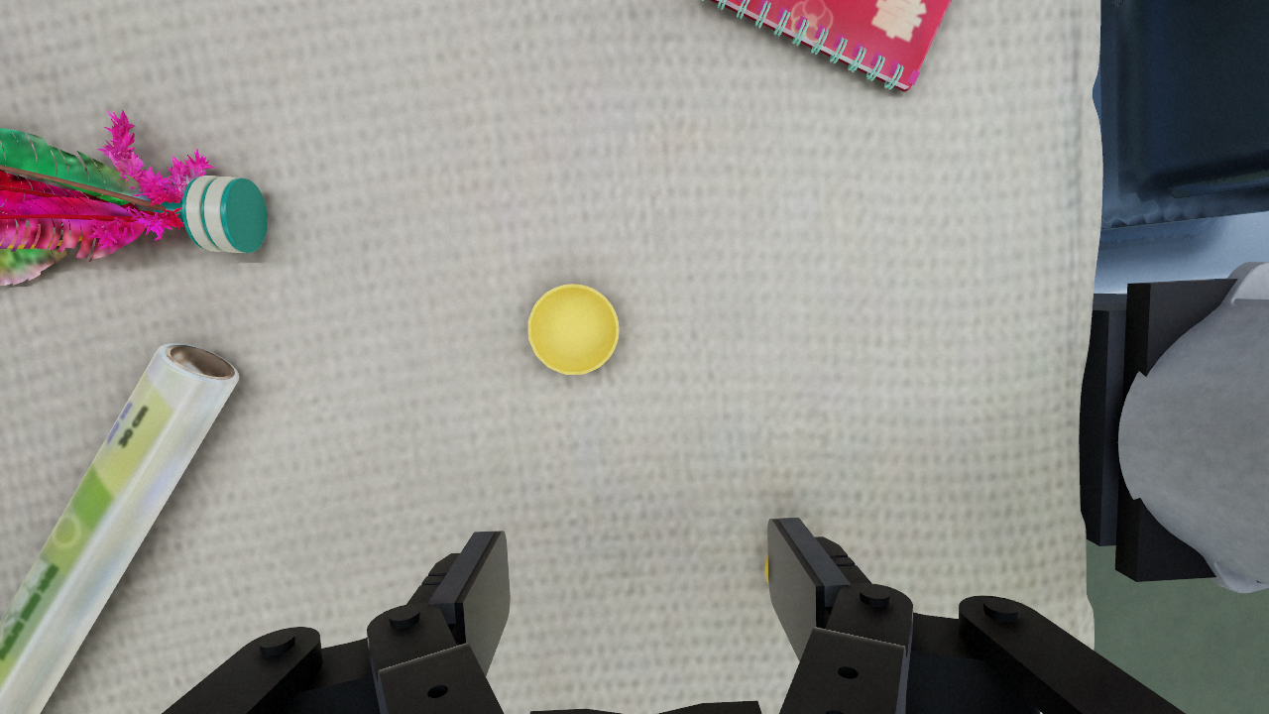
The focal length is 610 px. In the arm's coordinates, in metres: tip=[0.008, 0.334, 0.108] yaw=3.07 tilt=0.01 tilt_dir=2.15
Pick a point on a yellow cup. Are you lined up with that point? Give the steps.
Yellow cup: pixel (575, 318)
Spot straight below the gripper: (629, 404)
Error right in the picture ≈ -0.028 m
Error up in the picture ≈ 0.050 m
Picture right, in the arm's axes = (cos(yaw), sin(yaw)) = (cos(3.07), sin(3.07)) = (-0.997, 0.072)
Picture up, in the arm's axes = (-sin(yaw), cos(yaw)) = (-0.072, -0.997)
Move = error right × picture right + error up × picture up = -0.028 × (-0.997, 0.072) + 0.050 × (-0.072, -0.997) = (0.024, -0.052) m
New position = tip + move = (0.008, 0.334) + (0.024, -0.052) = (0.032, 0.282) m
Distance to move = √(0.024² + (-0.052)²) = 0.057 m
Lined up (within 0.02 m)? 0.057 ≥ 0.02, so no
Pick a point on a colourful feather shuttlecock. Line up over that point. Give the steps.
Colourful feather shuttlecock: pixel (233, 213)
Spot straight below the gripper: (629, 404)
Error right in the picture ≈ -0.189 m
Error up in the picture ≈ 0.110 m
Picture right, in the arm's axes = (cos(yaw), sin(yaw)) = (cos(3.07), sin(3.07)) = (-0.997, 0.072)
Picture up, in the arm's axes = (-sin(yaw), cos(yaw)) = (-0.072, -0.997)
Move = error right × picture right + error up × picture up = -0.189 × (-0.997, 0.072) + 0.110 × (-0.072, -0.997) = (0.181, -0.123) m
New position = tip + move = (0.008, 0.334) + (0.181, -0.123) = (0.189, 0.211) m
Distance to move = √(0.181² + (-0.123)²) = 0.219 m
Already lined up (within 0.02 m)? 0.219 ≥ 0.02, so no
